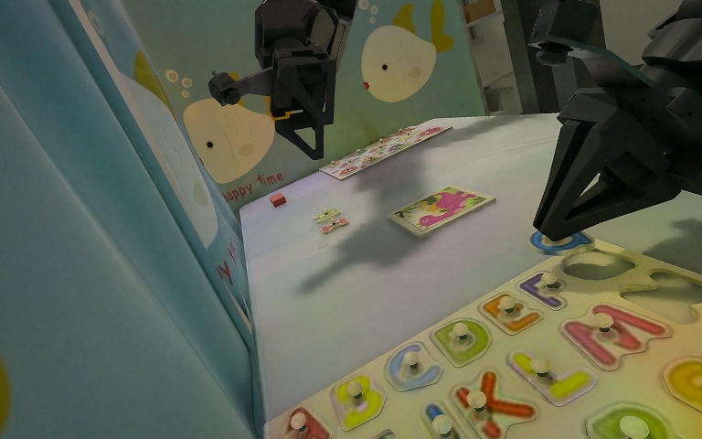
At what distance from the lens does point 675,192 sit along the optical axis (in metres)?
0.240

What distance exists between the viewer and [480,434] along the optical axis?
196mm

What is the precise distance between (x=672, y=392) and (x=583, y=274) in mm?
109

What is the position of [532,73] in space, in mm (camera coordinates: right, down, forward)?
(350, -281, 734)

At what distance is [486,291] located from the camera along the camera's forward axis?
12.14 inches

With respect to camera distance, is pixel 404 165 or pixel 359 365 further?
pixel 404 165

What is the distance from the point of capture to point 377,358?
0.286 meters

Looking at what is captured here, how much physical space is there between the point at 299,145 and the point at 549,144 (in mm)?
363

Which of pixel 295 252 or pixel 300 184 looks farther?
pixel 300 184

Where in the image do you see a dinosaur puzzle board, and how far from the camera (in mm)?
[391, 216], 519 mm

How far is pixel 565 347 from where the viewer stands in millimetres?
224

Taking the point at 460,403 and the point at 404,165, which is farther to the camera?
the point at 404,165

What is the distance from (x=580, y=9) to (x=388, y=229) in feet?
1.051

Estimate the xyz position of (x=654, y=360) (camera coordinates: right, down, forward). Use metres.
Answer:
(0.157, 0.073, 0.197)

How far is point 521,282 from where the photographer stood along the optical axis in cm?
29.1

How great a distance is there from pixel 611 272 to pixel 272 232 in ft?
1.701

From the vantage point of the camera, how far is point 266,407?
0.930 ft

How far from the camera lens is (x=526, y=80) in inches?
29.68

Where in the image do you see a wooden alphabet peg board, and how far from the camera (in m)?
(664, 302), 0.231 m
